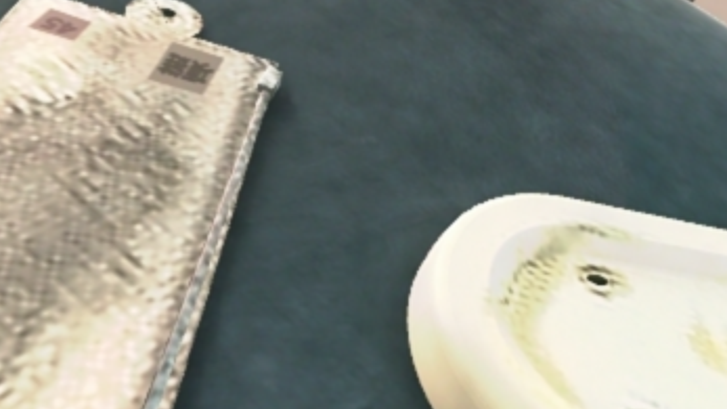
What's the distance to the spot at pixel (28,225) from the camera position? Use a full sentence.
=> The distance between the camera and the spot at pixel (28,225) comes out to 18.2 cm.
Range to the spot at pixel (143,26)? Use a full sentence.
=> The depth of the spot at pixel (143,26) is 25.3 cm.
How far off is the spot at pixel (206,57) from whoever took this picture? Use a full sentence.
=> The spot at pixel (206,57) appears at a camera distance of 25.1 cm.
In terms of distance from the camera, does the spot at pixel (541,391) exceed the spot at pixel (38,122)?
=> no
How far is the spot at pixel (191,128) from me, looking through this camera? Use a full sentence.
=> Measured from the camera, the spot at pixel (191,128) is 22.3 cm away.
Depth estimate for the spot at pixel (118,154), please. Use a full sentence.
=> The spot at pixel (118,154) sits 20.7 cm from the camera.
